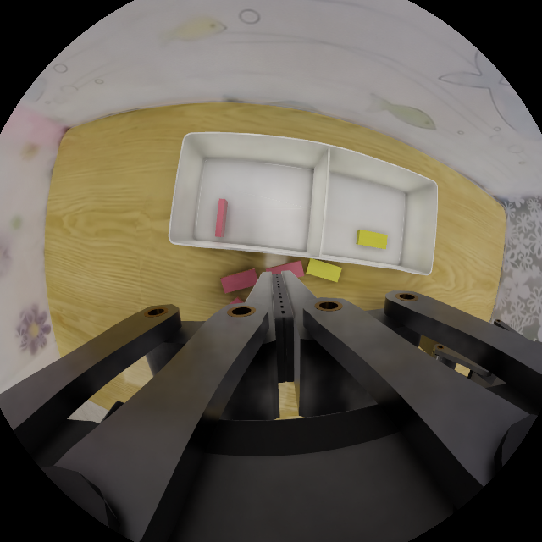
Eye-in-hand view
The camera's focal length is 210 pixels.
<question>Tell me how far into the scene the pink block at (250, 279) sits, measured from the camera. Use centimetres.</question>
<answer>26.0 cm.</answer>
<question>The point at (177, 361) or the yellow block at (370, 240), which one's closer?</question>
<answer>The point at (177, 361).</answer>
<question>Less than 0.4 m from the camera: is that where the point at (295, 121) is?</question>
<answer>Yes.</answer>
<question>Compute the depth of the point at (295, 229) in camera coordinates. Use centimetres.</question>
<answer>25.7 cm.</answer>
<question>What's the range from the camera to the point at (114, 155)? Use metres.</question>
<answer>0.231 m.</answer>
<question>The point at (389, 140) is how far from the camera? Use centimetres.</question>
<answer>24.2 cm.</answer>
